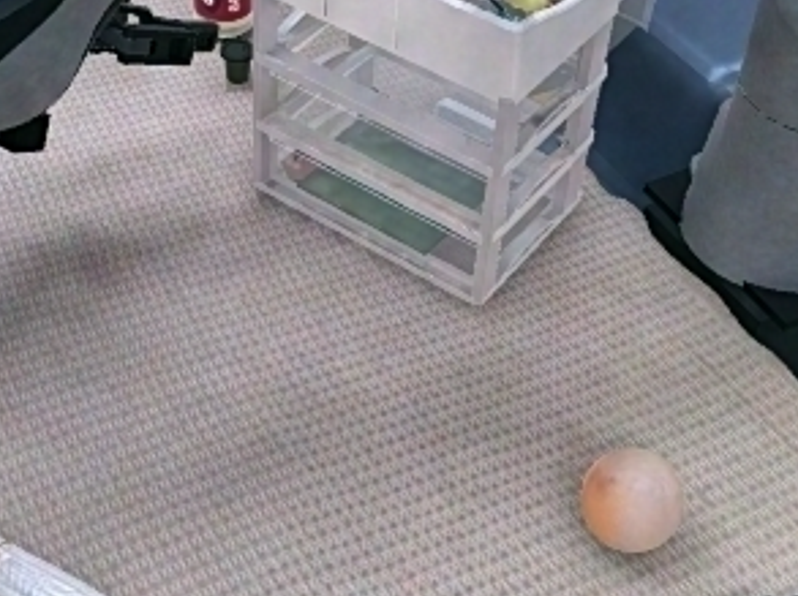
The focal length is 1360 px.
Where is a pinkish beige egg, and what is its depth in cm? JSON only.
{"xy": [635, 504], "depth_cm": 79.4}
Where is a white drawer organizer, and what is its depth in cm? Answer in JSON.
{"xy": [472, 85], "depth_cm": 87.5}
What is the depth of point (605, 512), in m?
0.80
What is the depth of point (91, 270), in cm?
98.1
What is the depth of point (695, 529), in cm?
85.1
